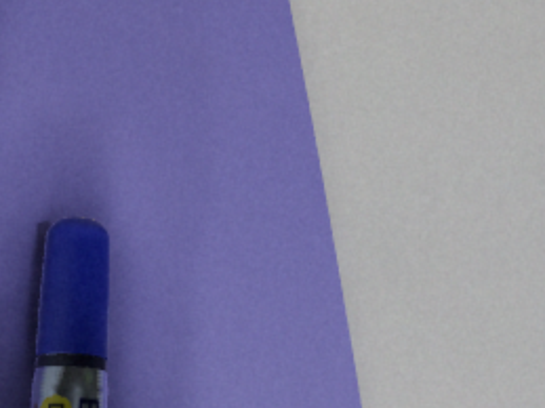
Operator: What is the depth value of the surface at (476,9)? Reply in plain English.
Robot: Seen from the camera, the surface at (476,9) lies at a depth of 11.3 inches.
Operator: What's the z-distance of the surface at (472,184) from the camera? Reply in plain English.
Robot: In this image, the depth of the surface at (472,184) is roughly 10.4 inches.
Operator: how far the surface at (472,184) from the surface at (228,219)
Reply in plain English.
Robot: The surface at (472,184) and the surface at (228,219) sit about 3.4 inches from each other.
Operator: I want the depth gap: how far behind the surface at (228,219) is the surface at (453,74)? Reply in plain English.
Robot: Depth-wise, the surface at (453,74) exceeds the surface at (228,219) by 2.1 inches.
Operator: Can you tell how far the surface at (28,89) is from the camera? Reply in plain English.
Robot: The surface at (28,89) lies at roughly 8.3 inches from the camera.
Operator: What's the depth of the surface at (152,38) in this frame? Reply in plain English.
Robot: The surface at (152,38) sits 9.1 inches from the camera.
